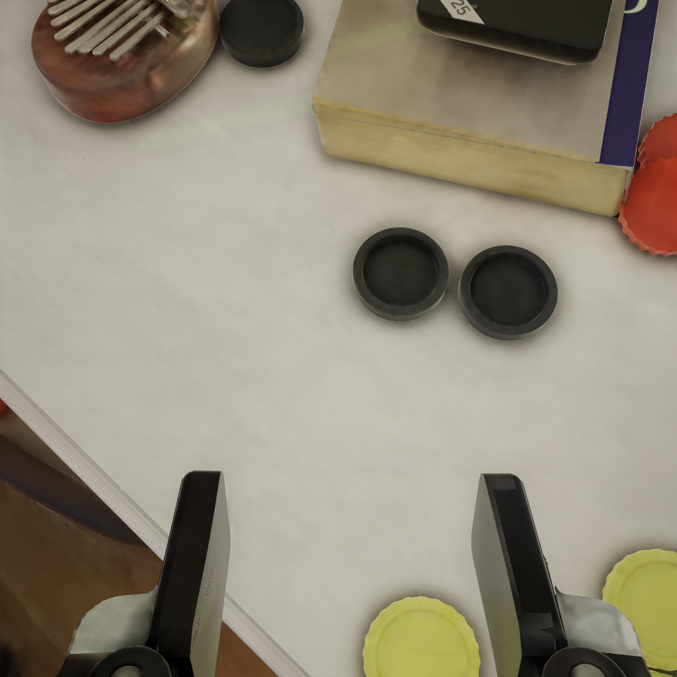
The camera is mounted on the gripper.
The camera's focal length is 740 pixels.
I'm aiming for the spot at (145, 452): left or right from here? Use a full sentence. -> With respect to the fingers, the spot at (145, 452) is located on the left.
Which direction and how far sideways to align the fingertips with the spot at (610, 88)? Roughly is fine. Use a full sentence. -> For the fingers to line up with the spot at (610, 88), the hand should shift 9 cm right.
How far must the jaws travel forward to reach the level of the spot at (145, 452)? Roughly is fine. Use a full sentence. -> Along the gripper's pointing direction, the spot at (145, 452) lies ahead of the fingertips by 7 cm.
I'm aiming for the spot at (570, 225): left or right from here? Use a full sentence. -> The lateral correction needed for the spot at (570, 225) is to the right.
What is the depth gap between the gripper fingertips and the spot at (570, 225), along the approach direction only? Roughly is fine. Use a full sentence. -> The forward offset of the spot at (570, 225) from the gripper's fingertips along the gripper's axis is 13 cm.
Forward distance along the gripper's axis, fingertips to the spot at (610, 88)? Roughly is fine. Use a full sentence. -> The approach depth from the fingertips to the spot at (610, 88) is about 14 cm.
